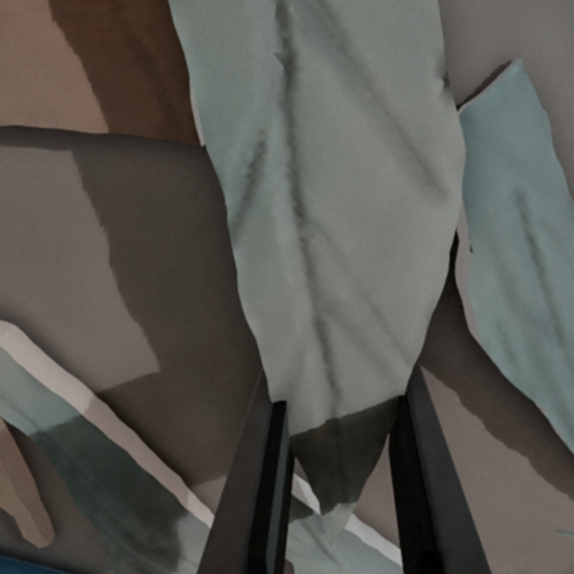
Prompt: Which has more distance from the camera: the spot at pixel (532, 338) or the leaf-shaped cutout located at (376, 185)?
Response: the spot at pixel (532, 338)

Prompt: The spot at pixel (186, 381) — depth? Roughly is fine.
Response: about 15 centimeters

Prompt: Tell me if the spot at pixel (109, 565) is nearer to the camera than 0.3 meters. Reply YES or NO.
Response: YES

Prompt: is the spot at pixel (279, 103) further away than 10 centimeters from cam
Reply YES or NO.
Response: NO

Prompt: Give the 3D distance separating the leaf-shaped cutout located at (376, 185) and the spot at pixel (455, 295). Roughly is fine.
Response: about 6 centimeters

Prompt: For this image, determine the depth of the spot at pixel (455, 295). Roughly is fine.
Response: about 13 centimeters

